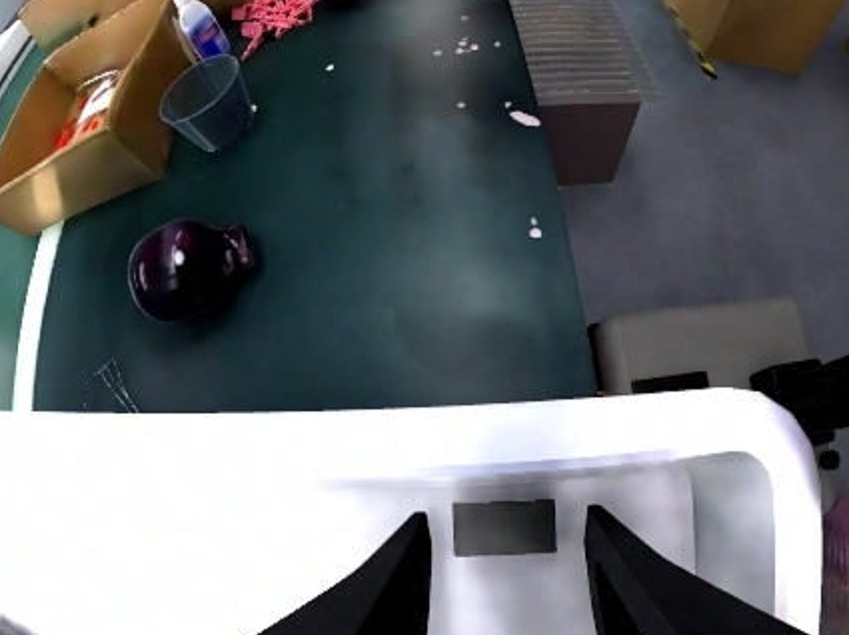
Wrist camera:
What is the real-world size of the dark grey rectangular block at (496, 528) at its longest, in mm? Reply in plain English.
At full length, the dark grey rectangular block at (496, 528) measures close to 28 mm.
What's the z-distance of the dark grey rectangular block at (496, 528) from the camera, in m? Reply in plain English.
The dark grey rectangular block at (496, 528) lies at roughly 0.118 m from the camera.
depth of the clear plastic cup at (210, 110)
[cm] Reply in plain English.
The clear plastic cup at (210, 110) sits 22.3 cm from the camera.
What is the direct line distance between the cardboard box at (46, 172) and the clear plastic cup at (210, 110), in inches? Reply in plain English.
A straight line from the cardboard box at (46, 172) to the clear plastic cup at (210, 110) would be 5.9 in long.
